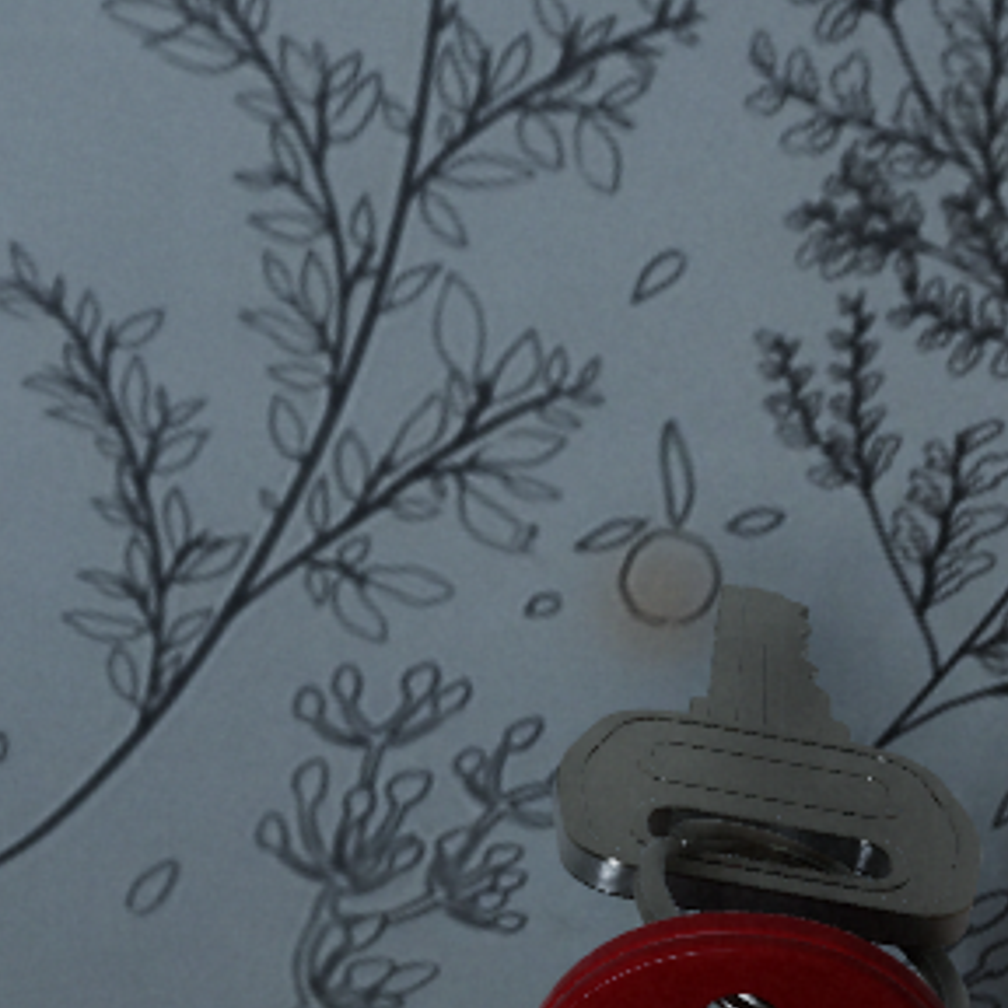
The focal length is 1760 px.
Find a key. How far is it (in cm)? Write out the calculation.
Location: (708, 778)
Opposite edges: (556, 830), (979, 844)
Apparent span = sqrt((979 - 556)**2 + (844 - 830)**2) = 423 px
Actual span ~ 2.5 cm
Distance = focal length * actual span / apparent span = 1760 * 2.5 / 423 = 10.4 cm
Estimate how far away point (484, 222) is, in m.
0.150
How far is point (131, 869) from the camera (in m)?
0.167
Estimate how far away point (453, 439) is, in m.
0.155
